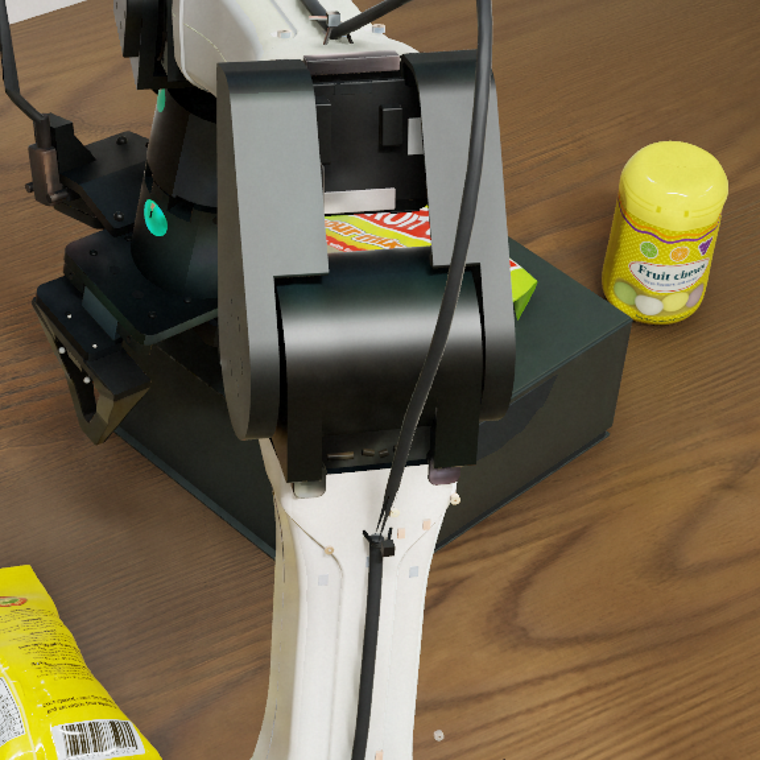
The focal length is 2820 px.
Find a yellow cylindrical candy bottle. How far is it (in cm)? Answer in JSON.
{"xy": [668, 215], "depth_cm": 150.8}
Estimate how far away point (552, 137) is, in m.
1.694
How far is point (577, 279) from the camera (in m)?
1.598
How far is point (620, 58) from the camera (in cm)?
175.4
